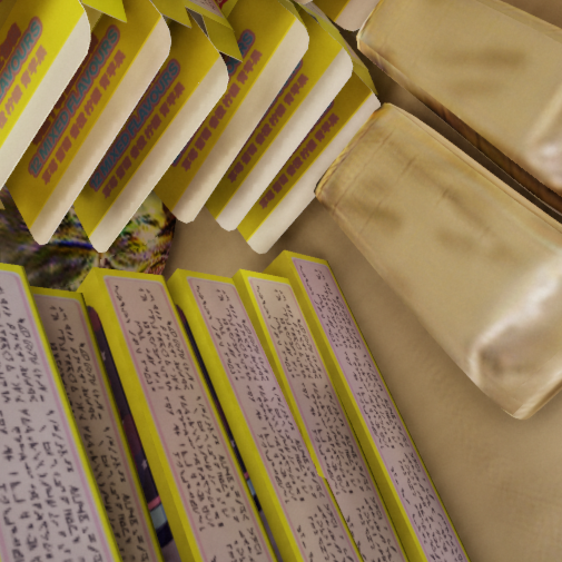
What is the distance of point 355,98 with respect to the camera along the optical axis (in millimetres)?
280

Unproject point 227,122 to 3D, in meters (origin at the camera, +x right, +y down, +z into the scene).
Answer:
(-0.022, -0.064, 0.260)

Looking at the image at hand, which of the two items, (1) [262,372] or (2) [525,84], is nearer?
(2) [525,84]

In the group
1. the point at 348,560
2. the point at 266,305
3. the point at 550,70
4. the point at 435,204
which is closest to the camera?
the point at 550,70

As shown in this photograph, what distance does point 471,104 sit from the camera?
7.75 inches

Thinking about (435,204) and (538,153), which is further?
(435,204)

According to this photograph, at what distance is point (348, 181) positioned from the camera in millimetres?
263

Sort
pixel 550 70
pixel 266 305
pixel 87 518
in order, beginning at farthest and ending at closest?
pixel 266 305, pixel 550 70, pixel 87 518

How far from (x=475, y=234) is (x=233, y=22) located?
0.429 ft

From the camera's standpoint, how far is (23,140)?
0.198m

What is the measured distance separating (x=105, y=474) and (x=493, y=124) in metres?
0.150

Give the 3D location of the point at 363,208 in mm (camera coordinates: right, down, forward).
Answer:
(33, -29, 252)

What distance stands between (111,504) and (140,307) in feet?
0.225

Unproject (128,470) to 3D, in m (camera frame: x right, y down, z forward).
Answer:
(-0.042, 0.053, 0.188)

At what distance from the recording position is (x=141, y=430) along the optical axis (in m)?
0.194

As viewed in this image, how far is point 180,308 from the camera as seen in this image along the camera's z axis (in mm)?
239

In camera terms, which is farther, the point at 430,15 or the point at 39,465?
the point at 430,15

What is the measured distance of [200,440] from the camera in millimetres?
200

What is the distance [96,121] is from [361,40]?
10.2cm

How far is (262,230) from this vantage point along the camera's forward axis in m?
0.315

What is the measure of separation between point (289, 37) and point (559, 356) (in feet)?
0.491

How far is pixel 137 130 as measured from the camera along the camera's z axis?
252 mm
